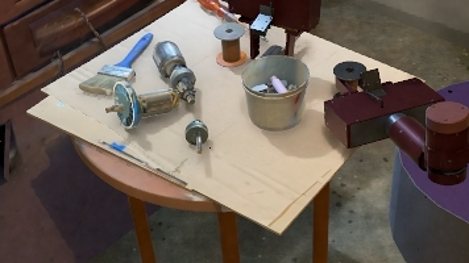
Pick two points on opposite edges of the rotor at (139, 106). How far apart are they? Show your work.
Real size ≈ 10.2 cm
Edge pixels: (113, 102), (169, 111)
Size in pixels = √((169 - 113)² + (111 - 102)²) = 57 px
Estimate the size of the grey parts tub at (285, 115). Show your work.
Real size ≈ 13.5 cm
Edge pixels: (275, 55), (275, 131)
Size in pixels = 131 - 55 = 76 px
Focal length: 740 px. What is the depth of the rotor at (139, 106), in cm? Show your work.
Depth = focal length · real size / size in pixels = 740 · 10.2 / 57 = 132.4 cm
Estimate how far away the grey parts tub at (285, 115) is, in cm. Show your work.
Depth = focal length · real size / size in pixels = 740 · 13.5 / 76 = 131.4 cm
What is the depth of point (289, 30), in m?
1.277
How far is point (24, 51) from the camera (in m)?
1.527
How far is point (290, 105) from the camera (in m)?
1.197
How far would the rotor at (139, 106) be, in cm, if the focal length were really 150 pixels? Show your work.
Depth = focal length · real size / size in pixels = 150 · 10.2 / 57 = 26.8 cm
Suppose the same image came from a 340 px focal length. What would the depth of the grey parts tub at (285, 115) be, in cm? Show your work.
Depth = focal length · real size / size in pixels = 340 · 13.5 / 76 = 60.4 cm
